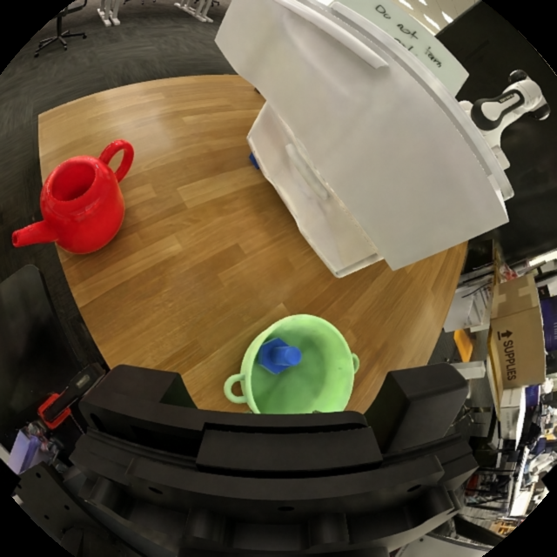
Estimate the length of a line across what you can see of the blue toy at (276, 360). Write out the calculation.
True size ≈ 4.5 cm
Edges: (270, 372), (286, 342)
Apparent size = sqrt((286 - 270)^2 + (372 - 342)^2) = 34 px
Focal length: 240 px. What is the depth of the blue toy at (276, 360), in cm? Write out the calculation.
Distance = focal length * true size / apparent size = 240 * 4.5 / 34 = 31.8 cm
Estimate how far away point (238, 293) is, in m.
0.32
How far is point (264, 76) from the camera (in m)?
0.12
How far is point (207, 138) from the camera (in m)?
0.37
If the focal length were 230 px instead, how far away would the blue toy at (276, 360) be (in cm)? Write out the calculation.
Distance = focal length * true size / apparent size = 230 * 4.5 / 34 = 30.4 cm
